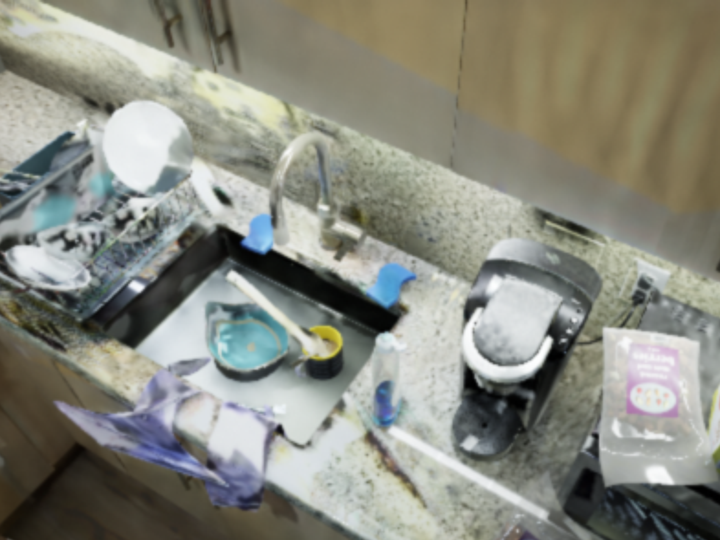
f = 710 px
Measured across, the clear plastic food bag at <658, 388> comes to 0.4 feet.
From the viewpoint of this photo, the purple cloth at <248, 442> is 4.2 feet away.
The physical width of the white plate comes out to 0.6 feet.
